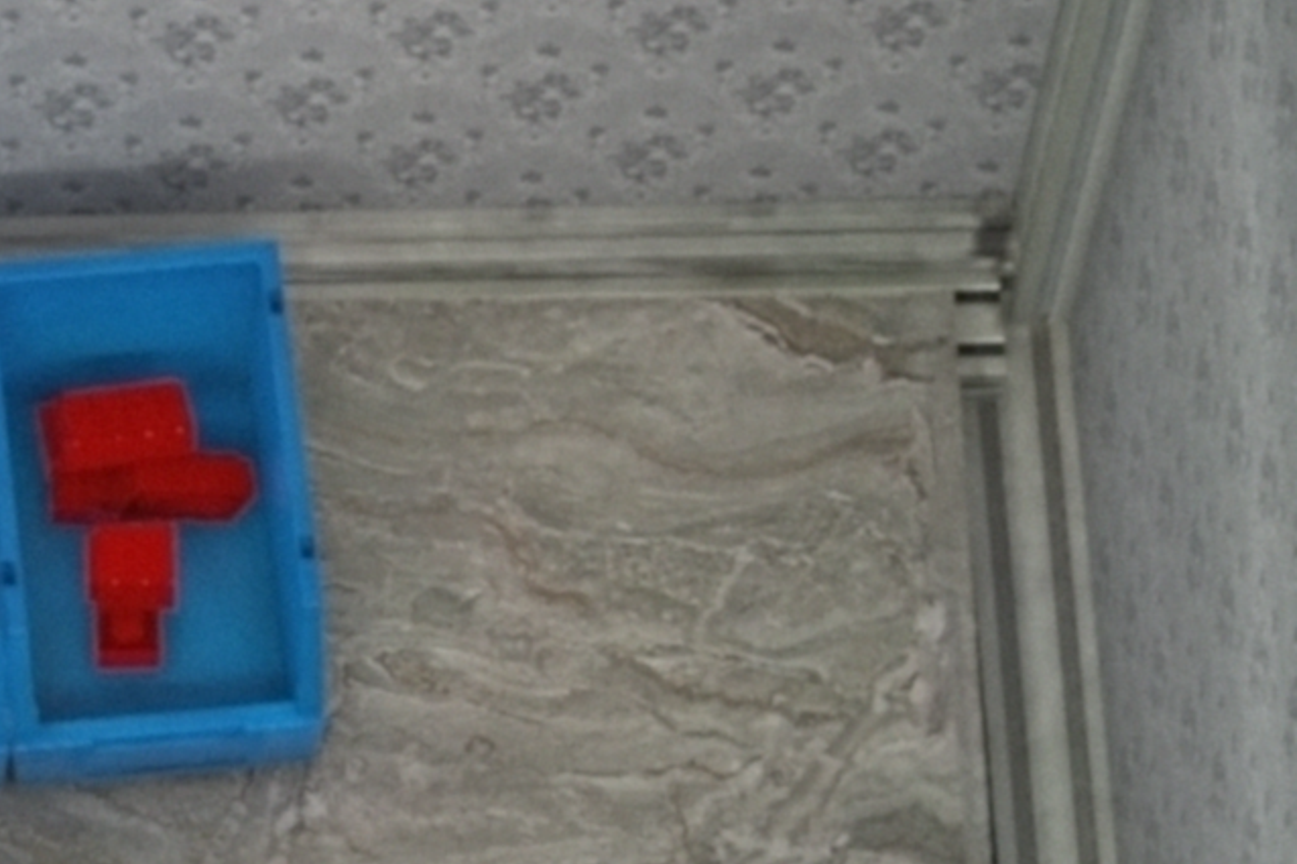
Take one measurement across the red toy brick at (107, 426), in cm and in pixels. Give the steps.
Actual size ≈ 6.7 cm
Edge pixels: (55, 434), (190, 415)
Size in the image = √((190 − 55)² + (434 − 415)²) = 136 px
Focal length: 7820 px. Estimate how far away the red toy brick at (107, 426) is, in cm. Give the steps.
Depth = focal length × actual size ÷ size in the image = 7820 × 6.7 ÷ 136 = 385.2 cm
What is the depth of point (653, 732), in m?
3.802
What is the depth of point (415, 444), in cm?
386.8
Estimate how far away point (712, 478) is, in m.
3.864
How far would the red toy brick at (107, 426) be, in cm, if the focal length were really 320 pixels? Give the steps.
Depth = focal length × actual size ÷ size in the image = 320 × 6.7 ÷ 136 = 15.8 cm
